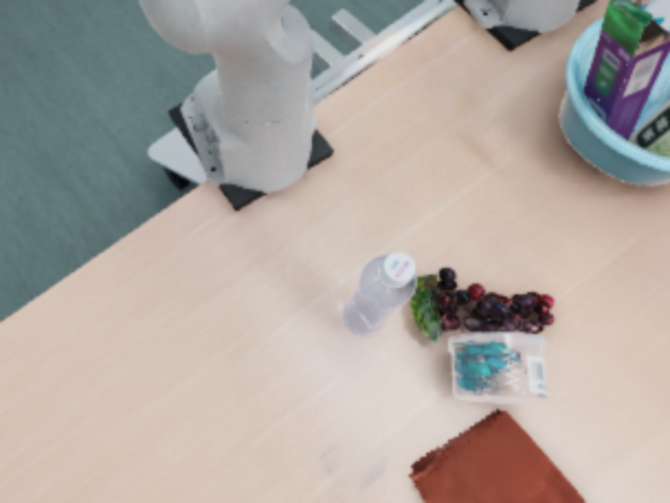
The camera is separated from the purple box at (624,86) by 70.7 cm.
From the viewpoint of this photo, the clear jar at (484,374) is 61.0 cm away.
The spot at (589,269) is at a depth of 78.0 cm.
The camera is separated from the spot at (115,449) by 57.9 cm.
